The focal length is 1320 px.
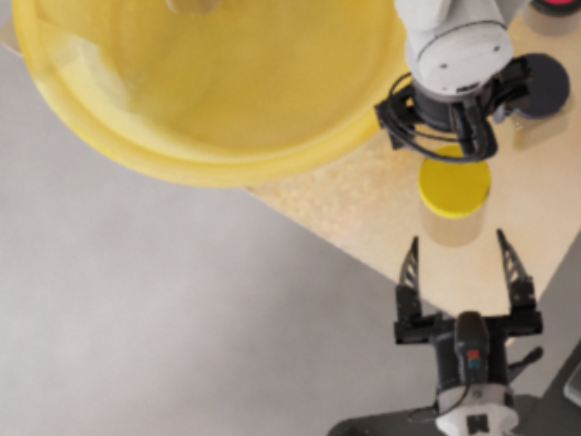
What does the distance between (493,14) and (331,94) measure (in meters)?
0.487

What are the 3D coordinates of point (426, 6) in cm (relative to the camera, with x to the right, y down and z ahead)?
(10.4, -16.3, 100.6)

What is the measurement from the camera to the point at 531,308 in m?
1.319

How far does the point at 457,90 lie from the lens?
42.92 inches

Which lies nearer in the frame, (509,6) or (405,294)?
(509,6)

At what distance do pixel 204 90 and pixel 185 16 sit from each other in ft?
0.316

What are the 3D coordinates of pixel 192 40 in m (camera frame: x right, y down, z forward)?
(-0.113, -0.206, 1.533)

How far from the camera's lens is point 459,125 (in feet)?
3.747

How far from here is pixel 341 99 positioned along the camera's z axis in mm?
1495

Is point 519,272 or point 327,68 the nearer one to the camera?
point 519,272

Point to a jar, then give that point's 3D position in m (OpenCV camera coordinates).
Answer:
(453, 229), at (0.168, 0.012, 1.355)

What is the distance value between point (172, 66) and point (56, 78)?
0.177 metres

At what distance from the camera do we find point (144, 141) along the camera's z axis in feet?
4.610

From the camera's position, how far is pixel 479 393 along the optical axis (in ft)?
4.132

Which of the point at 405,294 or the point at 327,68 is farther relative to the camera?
the point at 327,68

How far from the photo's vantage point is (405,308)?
132.3 cm

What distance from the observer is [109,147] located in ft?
4.470

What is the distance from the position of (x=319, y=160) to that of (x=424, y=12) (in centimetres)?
35.0
